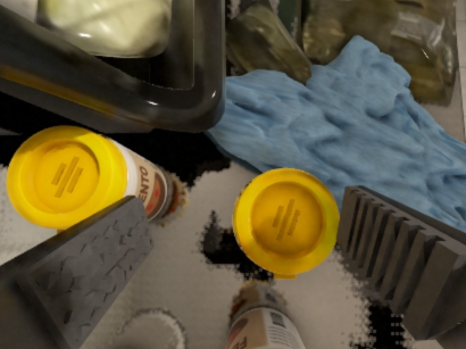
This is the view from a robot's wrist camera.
- How far does the small olive-green sachet at pixel (247, 32) sit from the gripper fingertips in inches? No need to be exact. Answer in JSON.
- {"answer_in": 7}
- What side-to-side motion aligns the claw with pixel (397, 133) in inches? No need to be exact. Answer in JSON. Use signs: + is right.
- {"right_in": 4}
- Tell me whether the jaws would still fall short of the jar at pixel (150, 180) once pushed 4 inches along their axis. Answer in JSON.
- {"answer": false}
- By how much, and which way, is pixel (390, 155) off to the side of the gripper in inches? No need to be exact. Answer in JSON. Count right as positive.
- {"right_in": 4}
- Looking at the image, is the jar at pixel (150, 180) situated on the gripper's left or right? Answer in JSON.
- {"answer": "left"}
